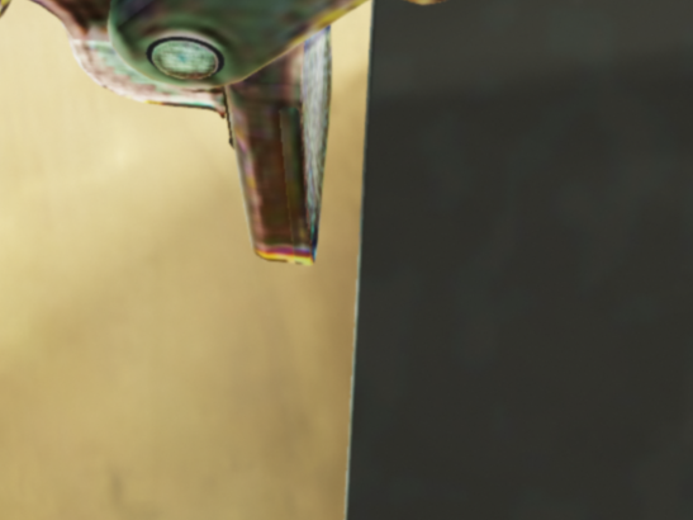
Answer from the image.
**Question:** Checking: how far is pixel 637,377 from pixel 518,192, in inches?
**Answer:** about 0.8 inches

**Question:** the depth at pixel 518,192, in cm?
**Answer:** about 13.9 centimeters

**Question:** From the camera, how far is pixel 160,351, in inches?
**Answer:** about 10.9 inches

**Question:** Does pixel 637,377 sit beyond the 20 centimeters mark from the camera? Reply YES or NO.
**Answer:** NO

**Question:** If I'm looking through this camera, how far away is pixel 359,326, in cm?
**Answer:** about 14.0 centimeters

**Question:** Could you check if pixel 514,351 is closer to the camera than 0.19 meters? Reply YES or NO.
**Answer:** YES

